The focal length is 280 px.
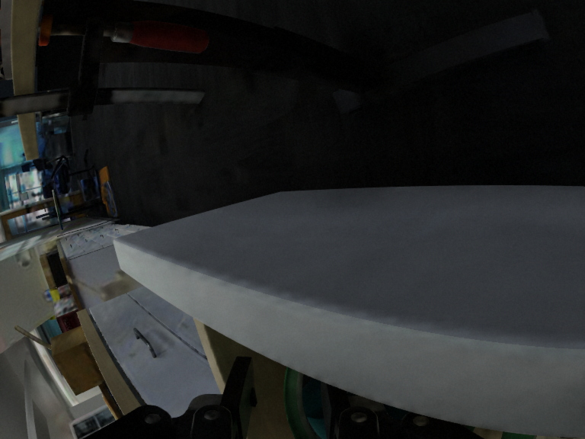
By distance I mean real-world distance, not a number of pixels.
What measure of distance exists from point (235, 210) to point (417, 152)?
0.767 m

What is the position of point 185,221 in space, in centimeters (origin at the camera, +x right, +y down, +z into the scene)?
(-6.1, 0.1, 15.2)

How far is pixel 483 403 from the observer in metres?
0.027

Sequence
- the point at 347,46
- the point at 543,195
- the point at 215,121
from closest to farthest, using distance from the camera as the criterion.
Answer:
the point at 543,195
the point at 347,46
the point at 215,121

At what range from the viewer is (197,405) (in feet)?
0.258

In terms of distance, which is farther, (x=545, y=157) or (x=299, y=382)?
(x=545, y=157)

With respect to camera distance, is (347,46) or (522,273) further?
(347,46)

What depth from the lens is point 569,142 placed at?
467 millimetres

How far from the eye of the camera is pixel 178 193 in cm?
180.2

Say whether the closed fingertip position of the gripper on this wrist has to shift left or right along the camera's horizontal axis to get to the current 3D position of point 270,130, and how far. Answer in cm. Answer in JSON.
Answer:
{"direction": "left", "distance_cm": 8.9}

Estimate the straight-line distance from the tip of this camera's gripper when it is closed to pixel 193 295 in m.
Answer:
0.069

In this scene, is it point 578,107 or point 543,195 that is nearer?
point 543,195

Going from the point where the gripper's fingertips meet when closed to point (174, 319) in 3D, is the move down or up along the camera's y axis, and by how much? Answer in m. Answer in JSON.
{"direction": "down", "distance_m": 0.170}

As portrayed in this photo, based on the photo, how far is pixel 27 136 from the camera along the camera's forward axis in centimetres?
21.0

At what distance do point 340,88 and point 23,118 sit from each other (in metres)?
0.661

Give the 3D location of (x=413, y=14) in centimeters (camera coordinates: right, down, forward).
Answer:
(36.9, -62.2, 64.2)

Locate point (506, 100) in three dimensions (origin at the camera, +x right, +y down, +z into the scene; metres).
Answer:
(0.579, -0.323, 0.561)

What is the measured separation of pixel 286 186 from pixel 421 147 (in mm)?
576

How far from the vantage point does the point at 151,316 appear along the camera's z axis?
628 millimetres

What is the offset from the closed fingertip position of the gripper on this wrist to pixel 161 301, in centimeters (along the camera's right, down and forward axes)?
(-36.9, 16.0, 59.7)

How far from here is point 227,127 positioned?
4.287 feet

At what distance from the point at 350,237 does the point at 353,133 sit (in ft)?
2.933

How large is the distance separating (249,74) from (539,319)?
1301 mm

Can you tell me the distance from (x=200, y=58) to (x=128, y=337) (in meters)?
0.590

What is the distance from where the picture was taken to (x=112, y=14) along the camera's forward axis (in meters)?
0.196

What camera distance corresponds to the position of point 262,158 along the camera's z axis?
1.206 meters

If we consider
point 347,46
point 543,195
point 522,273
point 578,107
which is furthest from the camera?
point 347,46
